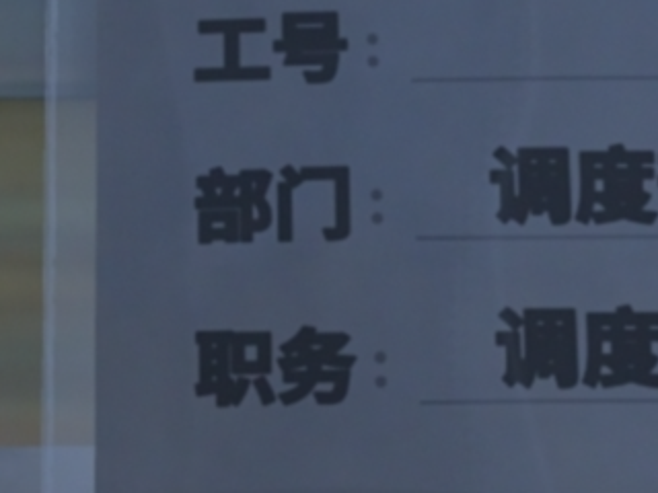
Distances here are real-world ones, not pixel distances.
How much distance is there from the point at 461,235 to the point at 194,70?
0.083 feet

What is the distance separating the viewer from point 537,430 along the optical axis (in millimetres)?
137

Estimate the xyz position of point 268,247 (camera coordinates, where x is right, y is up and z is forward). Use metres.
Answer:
(-0.005, 0.000, 0.140)

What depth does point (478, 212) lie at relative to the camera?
0.141 meters

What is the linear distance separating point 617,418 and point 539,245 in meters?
0.015

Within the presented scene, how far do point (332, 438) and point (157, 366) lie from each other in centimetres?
1.5

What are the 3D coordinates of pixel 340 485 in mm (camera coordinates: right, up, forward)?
(1, -18, 136)

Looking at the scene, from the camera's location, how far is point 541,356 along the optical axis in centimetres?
13.9

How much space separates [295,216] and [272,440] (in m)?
0.018

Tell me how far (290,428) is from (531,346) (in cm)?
2.0

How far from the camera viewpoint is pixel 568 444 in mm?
137

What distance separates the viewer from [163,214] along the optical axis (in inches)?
5.56

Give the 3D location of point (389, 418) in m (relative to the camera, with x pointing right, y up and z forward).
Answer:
(0.005, -0.013, 0.137)

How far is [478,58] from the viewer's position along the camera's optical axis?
14.5 cm

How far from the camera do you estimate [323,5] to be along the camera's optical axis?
0.477ft

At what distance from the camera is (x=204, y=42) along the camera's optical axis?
0.145 m

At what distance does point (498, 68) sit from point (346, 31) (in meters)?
0.012

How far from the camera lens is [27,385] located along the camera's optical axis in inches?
11.00
